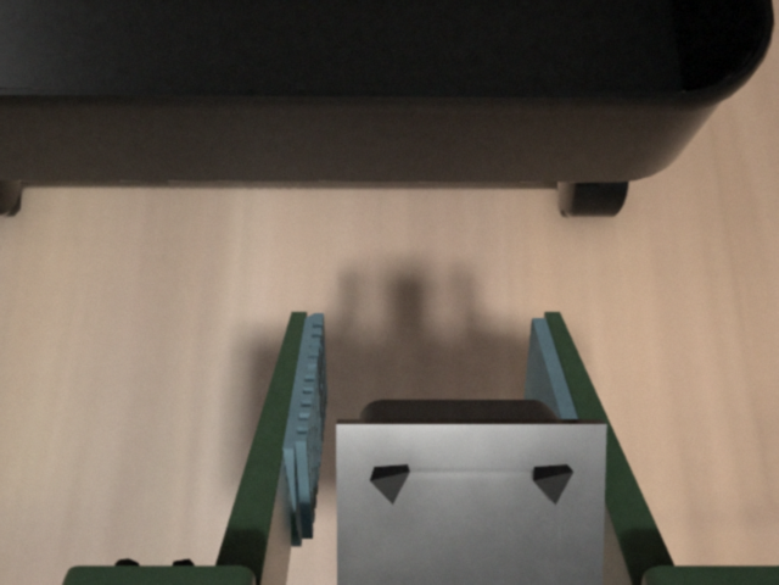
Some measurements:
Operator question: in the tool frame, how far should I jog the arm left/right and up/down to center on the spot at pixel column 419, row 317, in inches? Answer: Move the gripper 0.3 in right and 4.5 in down.
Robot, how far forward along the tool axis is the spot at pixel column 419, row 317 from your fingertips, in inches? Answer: The spot at pixel column 419, row 317: 8.0 in.
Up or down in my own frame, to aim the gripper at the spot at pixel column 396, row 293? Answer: The gripper should go down.
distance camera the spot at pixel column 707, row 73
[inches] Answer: Somewhere near 14.0 in.
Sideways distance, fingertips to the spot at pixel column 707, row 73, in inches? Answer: Looks like 5.2 in right.
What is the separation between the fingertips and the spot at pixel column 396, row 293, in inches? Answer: Around 9.4 in, I'd say.
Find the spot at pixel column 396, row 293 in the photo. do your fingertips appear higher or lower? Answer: The fingertips are lower in the photo.
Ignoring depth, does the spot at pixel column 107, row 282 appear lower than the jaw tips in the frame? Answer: No.
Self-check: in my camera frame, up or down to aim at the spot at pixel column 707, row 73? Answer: Needs to go up.
